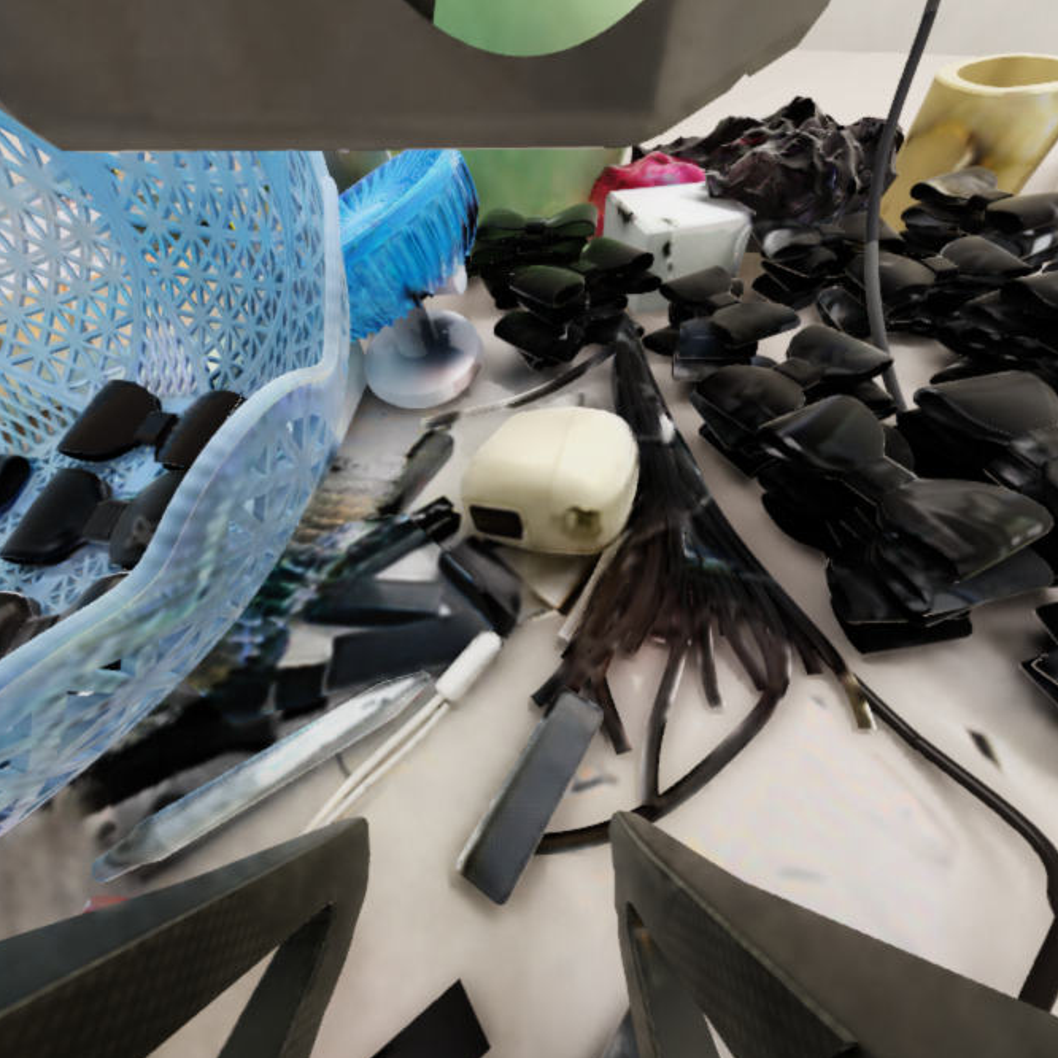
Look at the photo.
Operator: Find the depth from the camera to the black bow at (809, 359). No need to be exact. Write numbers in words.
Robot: Fifteen centimetres
